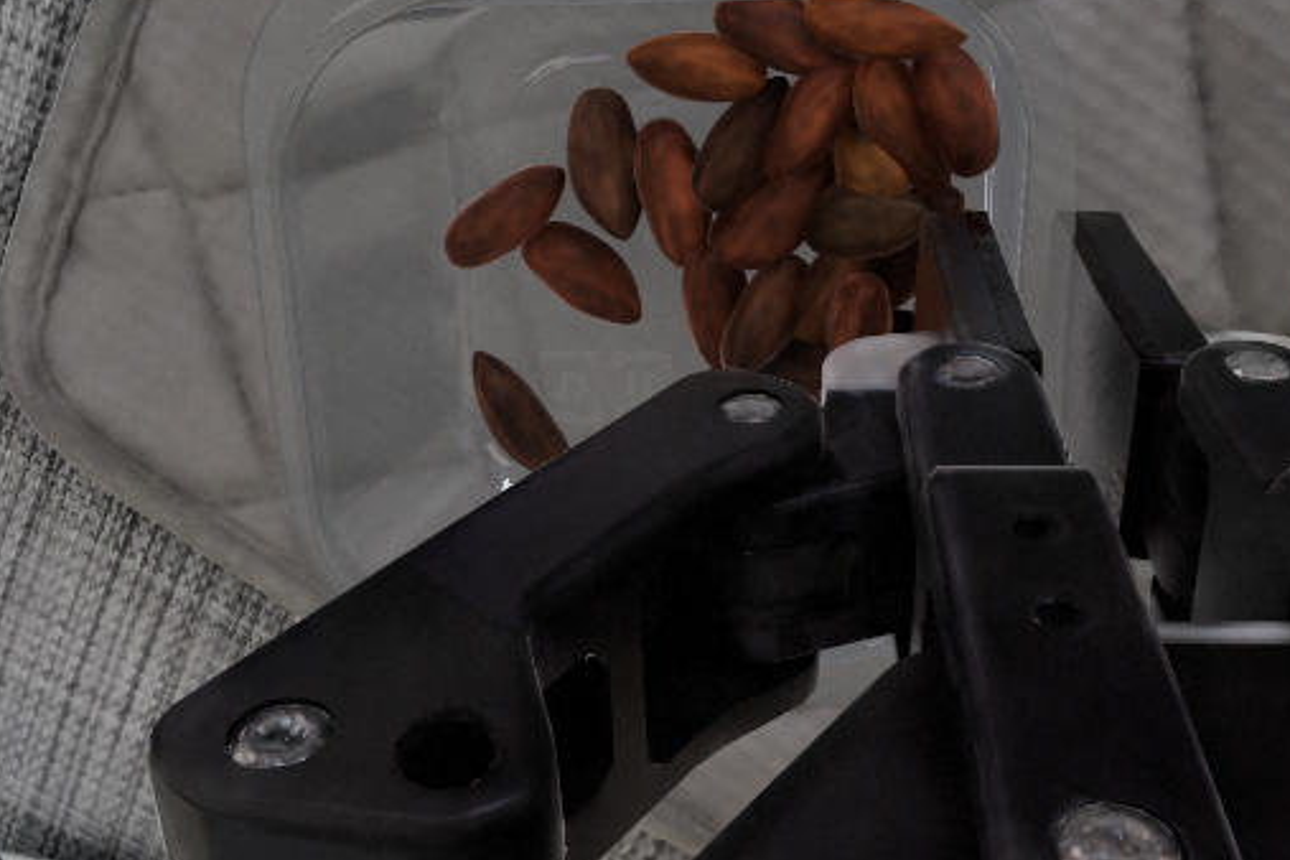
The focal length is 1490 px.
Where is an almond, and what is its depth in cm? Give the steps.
Position in the image: (596, 151)
Endpoints: (597, 86), (608, 233)
Size in pixels = √((608 - 597)² + (233 - 86)²) = 147 px
Physical size ≈ 1.8 cm
Depth = focal length × physical size / size in pixels = 1490 × 1.8 / 147 = 18.2 cm
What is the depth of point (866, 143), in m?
0.174
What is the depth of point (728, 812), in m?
0.258
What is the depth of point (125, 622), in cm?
28.3
